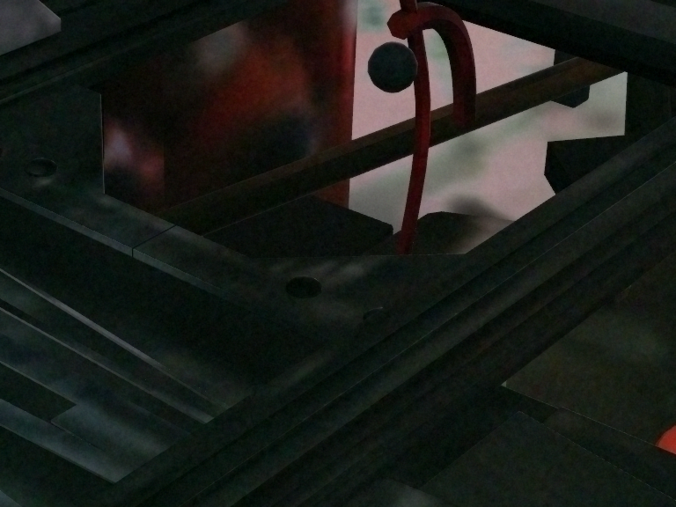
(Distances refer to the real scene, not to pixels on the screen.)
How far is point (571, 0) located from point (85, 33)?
0.136m

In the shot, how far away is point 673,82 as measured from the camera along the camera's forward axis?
1.624 ft

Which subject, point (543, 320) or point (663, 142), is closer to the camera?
point (543, 320)

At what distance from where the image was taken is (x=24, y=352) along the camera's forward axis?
36.2 centimetres

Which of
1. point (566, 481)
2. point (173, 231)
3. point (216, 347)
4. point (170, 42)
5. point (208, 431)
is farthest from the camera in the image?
point (170, 42)

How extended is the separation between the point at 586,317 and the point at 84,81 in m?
0.171

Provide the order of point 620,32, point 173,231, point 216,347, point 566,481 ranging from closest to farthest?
point 566,481, point 216,347, point 173,231, point 620,32

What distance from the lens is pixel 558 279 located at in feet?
1.192

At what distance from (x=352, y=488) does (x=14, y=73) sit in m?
0.185

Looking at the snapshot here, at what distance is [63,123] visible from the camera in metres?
0.454

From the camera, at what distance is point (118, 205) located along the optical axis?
41.6 cm

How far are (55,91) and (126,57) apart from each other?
2.8cm

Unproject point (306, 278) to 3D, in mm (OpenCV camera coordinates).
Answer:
(-7, 6, 385)

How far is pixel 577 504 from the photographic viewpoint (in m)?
0.324

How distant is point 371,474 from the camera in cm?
32.6

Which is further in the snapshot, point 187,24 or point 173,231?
point 187,24

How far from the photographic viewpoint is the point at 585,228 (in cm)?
37.9

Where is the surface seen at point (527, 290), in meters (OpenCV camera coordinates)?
(0.040, 0.008, 0.355)

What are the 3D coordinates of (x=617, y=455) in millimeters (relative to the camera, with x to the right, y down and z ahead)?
(56, 40, 339)

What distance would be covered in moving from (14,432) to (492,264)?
0.349ft

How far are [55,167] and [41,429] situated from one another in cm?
10.8

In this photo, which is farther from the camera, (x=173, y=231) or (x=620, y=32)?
(x=620, y=32)

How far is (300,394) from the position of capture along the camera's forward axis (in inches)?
12.61
